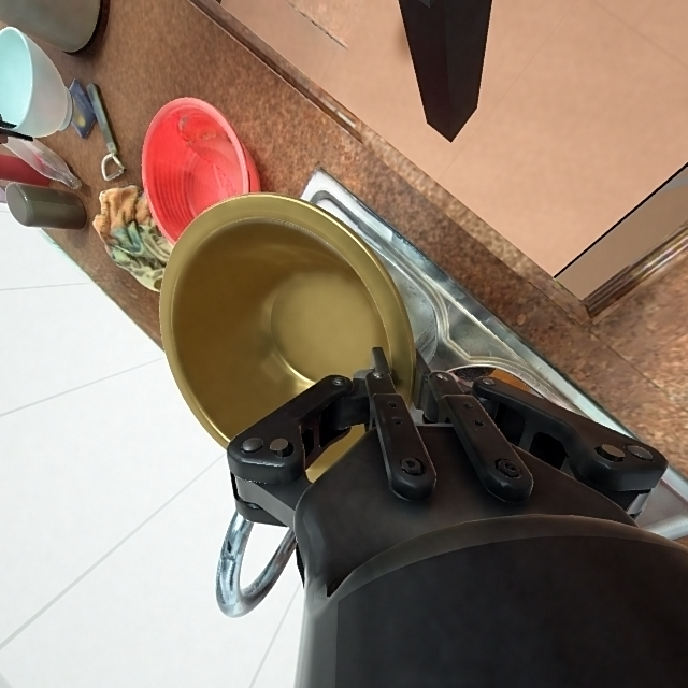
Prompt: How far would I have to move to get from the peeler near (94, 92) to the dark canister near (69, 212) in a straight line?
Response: 26.3cm.

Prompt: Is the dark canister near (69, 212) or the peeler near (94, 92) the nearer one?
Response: The peeler.

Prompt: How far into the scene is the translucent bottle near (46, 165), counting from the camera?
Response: 61.0cm.

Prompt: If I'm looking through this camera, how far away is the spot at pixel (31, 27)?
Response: 46.9cm.

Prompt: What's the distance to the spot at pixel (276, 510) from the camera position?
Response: 7.6cm.

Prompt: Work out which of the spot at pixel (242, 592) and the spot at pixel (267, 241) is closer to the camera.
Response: The spot at pixel (267, 241).

